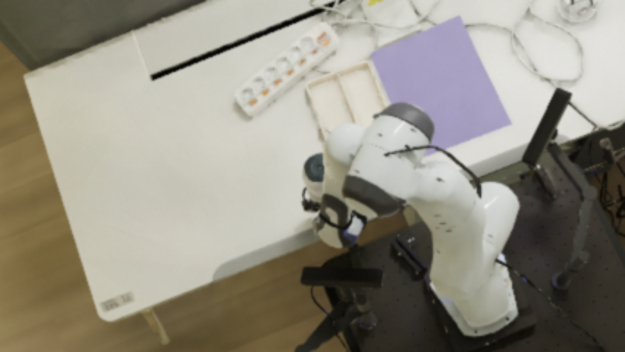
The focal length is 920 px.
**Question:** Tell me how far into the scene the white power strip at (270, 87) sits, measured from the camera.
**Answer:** Around 2.43 m

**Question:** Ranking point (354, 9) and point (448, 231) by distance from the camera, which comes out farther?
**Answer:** Point (354, 9)

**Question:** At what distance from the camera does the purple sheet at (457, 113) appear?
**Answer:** Around 2.40 m

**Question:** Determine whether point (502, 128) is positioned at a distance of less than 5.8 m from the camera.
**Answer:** Yes

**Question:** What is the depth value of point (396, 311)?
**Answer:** Around 2.23 m

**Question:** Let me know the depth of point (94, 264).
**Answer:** Around 2.37 m

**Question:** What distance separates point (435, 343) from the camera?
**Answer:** Around 2.20 m

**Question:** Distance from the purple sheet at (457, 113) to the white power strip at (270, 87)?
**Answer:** Around 0.49 m

